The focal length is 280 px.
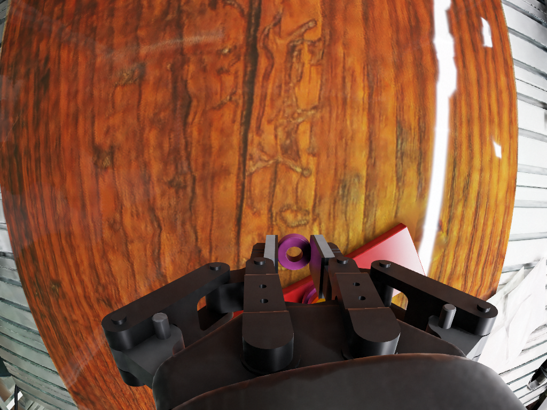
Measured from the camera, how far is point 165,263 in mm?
241

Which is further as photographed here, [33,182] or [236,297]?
[33,182]

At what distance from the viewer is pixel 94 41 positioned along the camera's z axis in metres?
0.198

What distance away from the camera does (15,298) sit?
10.24 inches

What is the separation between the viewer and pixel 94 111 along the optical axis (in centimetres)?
21.3

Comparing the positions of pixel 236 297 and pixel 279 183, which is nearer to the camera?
pixel 236 297

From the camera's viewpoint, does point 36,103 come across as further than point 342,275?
Yes

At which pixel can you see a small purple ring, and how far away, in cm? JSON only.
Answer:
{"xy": [302, 256], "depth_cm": 15.7}

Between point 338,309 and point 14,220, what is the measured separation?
1.214 ft

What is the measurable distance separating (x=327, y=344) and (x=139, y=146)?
22.0 centimetres

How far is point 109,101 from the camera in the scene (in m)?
0.211

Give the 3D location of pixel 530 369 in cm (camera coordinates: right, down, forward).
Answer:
(46.9, 30.0, 28.9)

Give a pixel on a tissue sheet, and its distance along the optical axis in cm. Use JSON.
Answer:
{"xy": [525, 311], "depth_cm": 24.1}

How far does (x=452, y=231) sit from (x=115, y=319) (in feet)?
0.912

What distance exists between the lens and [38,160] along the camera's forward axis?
22.1cm

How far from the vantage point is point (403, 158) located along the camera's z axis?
221 mm

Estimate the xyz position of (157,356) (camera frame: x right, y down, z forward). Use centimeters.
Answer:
(-3.3, 4.3, 6.7)

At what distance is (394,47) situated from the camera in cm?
20.1

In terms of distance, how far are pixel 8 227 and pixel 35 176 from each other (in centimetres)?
9.7
